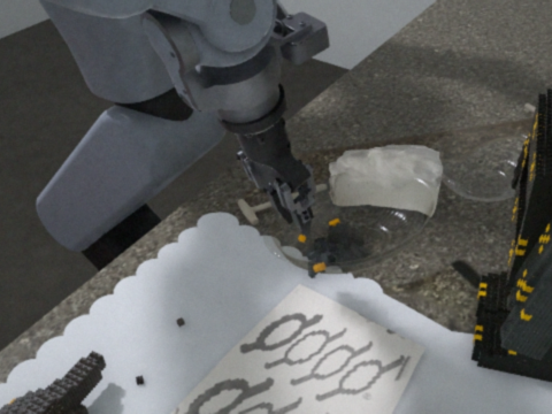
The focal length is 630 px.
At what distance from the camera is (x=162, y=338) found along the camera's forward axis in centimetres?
75.1

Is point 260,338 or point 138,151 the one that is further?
point 138,151

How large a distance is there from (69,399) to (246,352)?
7.59 inches

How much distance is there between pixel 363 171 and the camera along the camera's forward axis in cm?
88.9

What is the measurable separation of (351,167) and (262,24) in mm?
416

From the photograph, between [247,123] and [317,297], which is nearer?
[247,123]

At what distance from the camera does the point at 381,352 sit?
70.4cm

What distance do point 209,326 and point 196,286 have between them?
0.07 meters

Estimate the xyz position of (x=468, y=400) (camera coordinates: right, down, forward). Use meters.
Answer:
(0.203, 0.204, 0.660)

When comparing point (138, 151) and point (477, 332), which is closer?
point (477, 332)

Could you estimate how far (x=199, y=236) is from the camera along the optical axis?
34.93 inches

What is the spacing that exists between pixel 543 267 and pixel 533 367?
0.695ft

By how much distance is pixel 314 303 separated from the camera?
772mm

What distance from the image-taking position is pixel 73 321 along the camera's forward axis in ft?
2.56

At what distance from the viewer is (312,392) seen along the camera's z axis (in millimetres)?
677

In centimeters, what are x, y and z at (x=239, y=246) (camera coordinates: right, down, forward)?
(-4.9, 5.4, 86.6)

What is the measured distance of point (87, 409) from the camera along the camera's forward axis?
68.3cm
